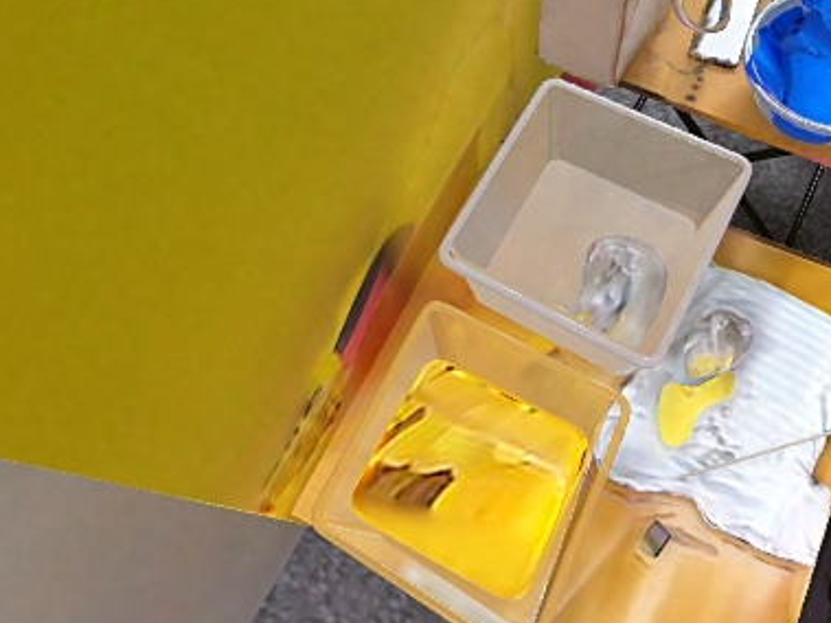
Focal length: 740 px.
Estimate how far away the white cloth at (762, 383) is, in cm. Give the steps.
Real span ≈ 31.2 cm
Endpoints: (701, 510), (802, 301)
Span in the image = √((802 - 701)² + (510 - 301)²) = 232 px
Depth = focal length × real span / span in the image = 740 × 31.2 / 232 = 99.5 cm
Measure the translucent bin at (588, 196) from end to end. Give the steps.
Real span ≈ 31.2 cm
Endpoints: (536, 333), (644, 116)
Span in the image = √((644 - 536)² + (333 - 116)²) = 242 px
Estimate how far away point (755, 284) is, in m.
1.004
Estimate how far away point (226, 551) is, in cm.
108.6
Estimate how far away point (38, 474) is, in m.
0.648
